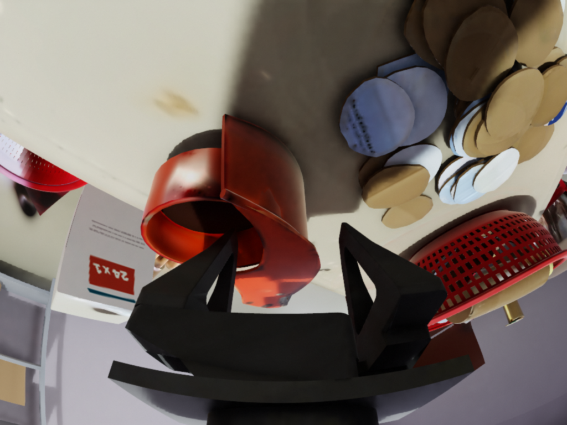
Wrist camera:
<question>depth of the red plastic basket at pixel (428,249)
(Unit: centimetres) Number only.</question>
<answer>27.9</answer>
<question>Quick one: depth of the white cardboard disc at pixel (380,133)? (Unit: centimetres) Number only.</question>
<answer>13.8</answer>
<question>Find the real distance, not the image one, between the brown cardboard disc at pixel (480,41) and the red plastic basket at pixel (428,249). (Unit: centimetres) Number only.</question>
<answer>24.6</answer>
